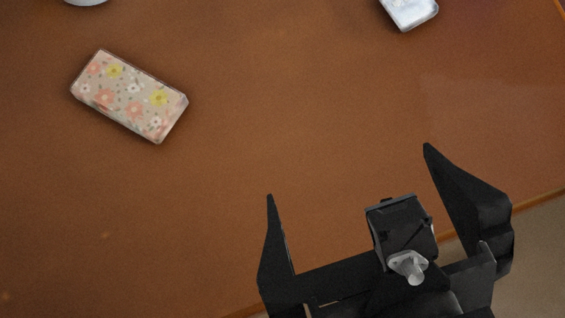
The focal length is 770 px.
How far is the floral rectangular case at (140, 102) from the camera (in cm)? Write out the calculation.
True span ≈ 10.9 cm
Endpoints: (83, 69), (175, 122)
Apparent span = √((175 - 83)² + (122 - 69)²) = 106 px
Distance = focal length × true span / apparent span = 770 × 10.9 / 106 = 79.2 cm
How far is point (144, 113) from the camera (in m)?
0.748
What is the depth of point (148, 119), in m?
0.746
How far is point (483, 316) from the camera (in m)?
0.393
